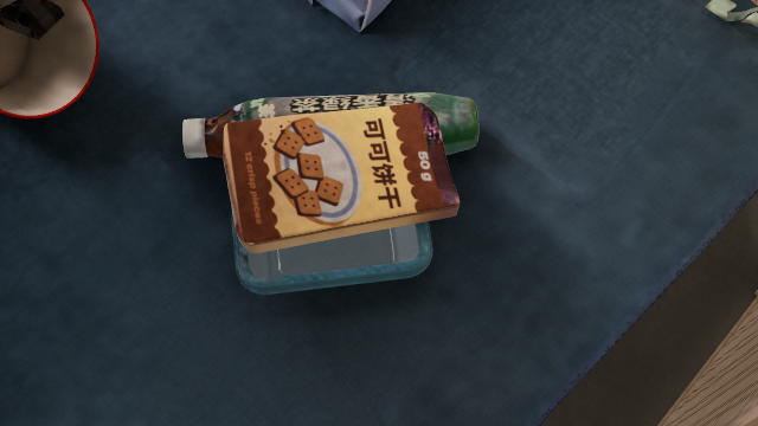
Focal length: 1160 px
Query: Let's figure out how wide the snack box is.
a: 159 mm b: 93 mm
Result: b
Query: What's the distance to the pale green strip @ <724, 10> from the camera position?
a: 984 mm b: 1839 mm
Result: a
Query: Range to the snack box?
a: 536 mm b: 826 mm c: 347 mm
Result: b
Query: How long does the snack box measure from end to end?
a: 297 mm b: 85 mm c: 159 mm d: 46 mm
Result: c
